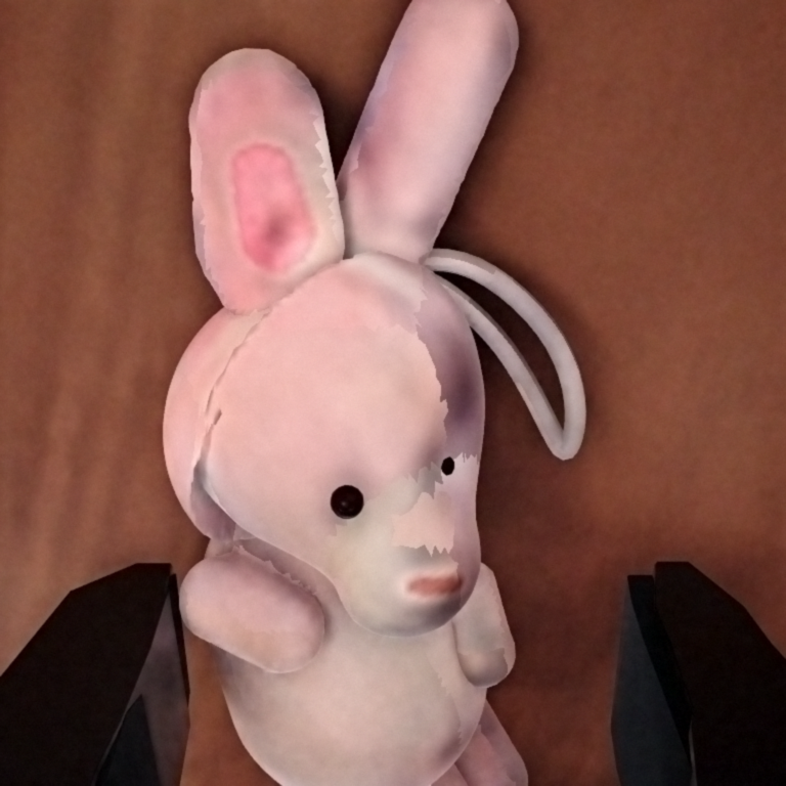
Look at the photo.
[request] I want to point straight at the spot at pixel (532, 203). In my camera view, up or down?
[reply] up
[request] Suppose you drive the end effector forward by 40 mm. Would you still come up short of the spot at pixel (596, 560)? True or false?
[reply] False
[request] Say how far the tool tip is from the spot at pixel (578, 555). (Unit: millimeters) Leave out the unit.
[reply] 32
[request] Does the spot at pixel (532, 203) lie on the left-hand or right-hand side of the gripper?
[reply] right
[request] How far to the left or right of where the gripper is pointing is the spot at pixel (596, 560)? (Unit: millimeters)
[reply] right by 29
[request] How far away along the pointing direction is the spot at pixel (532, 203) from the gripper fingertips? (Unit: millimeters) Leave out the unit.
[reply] 19
